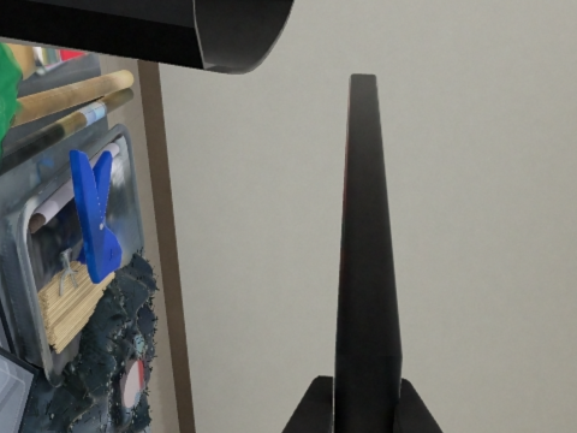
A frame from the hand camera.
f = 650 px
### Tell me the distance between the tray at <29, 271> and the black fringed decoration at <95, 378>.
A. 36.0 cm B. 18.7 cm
B. 18.7 cm

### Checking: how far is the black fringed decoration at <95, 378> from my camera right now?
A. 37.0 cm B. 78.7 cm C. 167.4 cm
B. 78.7 cm

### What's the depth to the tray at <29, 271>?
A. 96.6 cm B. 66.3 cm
B. 66.3 cm

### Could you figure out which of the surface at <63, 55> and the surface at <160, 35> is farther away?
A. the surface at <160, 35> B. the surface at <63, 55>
B. the surface at <63, 55>

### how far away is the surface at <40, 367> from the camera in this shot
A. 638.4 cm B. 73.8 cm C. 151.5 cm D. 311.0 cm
B. 73.8 cm

